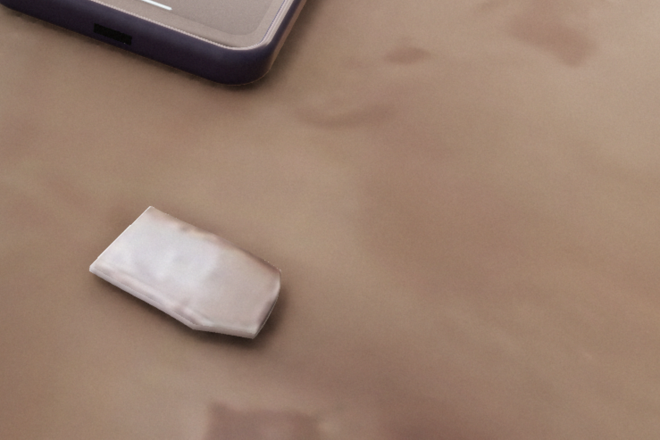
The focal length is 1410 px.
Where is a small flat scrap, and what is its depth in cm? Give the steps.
Pixel: (194, 290)
Endpoints: (121, 234), (268, 317)
Apparent size = sqrt((268 - 121)^2 + (317 - 234)^2) = 169 px
True size ≈ 4.1 cm
Distance = focal length * true size / apparent size = 1410 * 4.1 / 169 = 34.2 cm
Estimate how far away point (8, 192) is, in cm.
33.5
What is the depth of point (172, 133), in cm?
36.5
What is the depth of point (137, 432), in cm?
29.5
